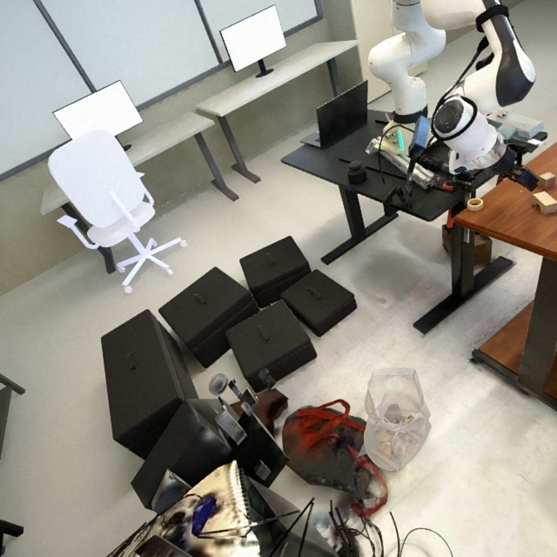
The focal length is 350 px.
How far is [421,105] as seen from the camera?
1.273 meters

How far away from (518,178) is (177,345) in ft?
6.077

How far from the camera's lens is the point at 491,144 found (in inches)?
31.18

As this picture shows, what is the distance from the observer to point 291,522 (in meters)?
0.931

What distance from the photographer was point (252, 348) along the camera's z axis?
1.699m

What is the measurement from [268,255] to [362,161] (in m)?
0.824

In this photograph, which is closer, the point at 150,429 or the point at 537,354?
the point at 537,354

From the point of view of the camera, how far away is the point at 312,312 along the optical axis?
1.810 meters

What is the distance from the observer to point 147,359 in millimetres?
1652

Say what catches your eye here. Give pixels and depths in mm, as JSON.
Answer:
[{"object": "laptop", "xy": [348, 118], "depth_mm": 1762}, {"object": "dark grey bag", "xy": [332, 440], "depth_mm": 1293}]

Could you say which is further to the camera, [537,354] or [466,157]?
[537,354]

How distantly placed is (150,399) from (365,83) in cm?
175.2

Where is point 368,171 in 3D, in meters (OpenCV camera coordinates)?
(0.385, -0.459, 1.488)

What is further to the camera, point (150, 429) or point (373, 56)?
point (150, 429)

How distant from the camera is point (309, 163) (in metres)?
1.731

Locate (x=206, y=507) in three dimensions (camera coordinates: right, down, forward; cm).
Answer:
(-18.6, 59.3, 90.1)

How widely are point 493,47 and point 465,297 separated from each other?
1.189m

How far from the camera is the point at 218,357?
1937mm
